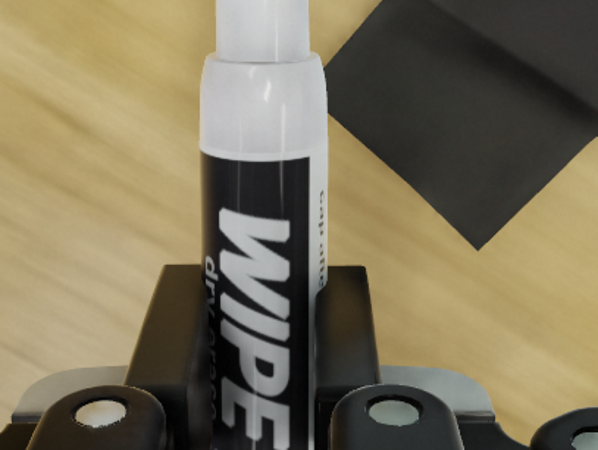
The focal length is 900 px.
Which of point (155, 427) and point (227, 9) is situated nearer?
point (155, 427)

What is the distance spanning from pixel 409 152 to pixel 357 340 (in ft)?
0.26

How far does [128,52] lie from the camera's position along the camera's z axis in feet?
0.56

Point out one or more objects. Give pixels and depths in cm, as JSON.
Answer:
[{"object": "black tape", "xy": [438, 69], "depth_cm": 17.1}]

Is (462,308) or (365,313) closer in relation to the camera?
(365,313)

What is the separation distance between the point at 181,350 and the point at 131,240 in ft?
0.29

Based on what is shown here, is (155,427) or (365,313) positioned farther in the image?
(365,313)

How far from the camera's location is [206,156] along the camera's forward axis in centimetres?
11.3

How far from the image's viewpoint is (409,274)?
7.38 inches

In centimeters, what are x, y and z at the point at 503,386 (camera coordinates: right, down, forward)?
(4.4, 3.5, 19.6)

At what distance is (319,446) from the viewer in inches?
3.77

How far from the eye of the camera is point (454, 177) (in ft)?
0.58

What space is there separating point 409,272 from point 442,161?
25mm

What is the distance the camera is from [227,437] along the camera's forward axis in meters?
0.12

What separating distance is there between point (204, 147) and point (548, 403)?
0.12m

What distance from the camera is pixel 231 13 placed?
0.11 m

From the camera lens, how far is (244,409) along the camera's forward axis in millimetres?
120

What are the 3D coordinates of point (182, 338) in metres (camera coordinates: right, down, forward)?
(-0.013, 0.013, 0.104)
